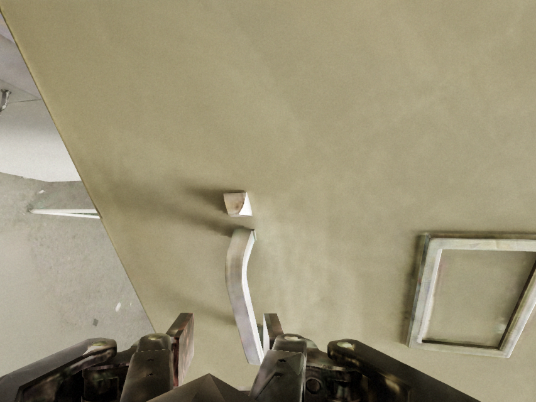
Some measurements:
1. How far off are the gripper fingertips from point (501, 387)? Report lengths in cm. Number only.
18.2
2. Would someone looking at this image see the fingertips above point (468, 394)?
yes
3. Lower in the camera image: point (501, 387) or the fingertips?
point (501, 387)
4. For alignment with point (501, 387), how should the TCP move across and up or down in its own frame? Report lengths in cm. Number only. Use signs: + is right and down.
17.1, 4.7
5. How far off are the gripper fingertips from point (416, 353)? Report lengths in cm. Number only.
12.6
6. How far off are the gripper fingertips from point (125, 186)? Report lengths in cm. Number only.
9.7
